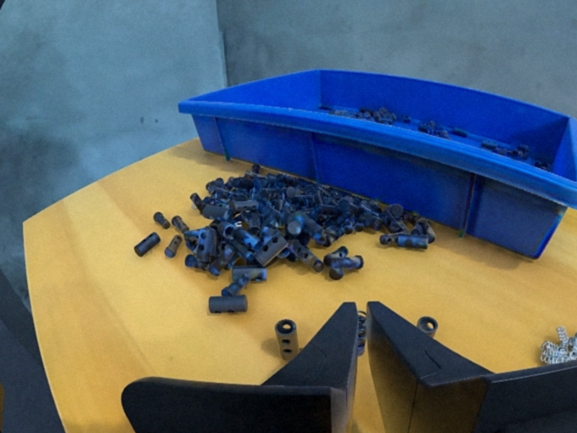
The estimated distance from the dark grey sleeve @ <230, 303> to point <348, 263> is six centimetres.
The dark grey sleeve @ <230, 303> sits fifteen centimetres from the camera.
By my estimate, point <348, 263> is seventeen centimetres from the camera.
Measured from the camera, point <176, 149> sits behind point <243, 158> by eight centimetres.
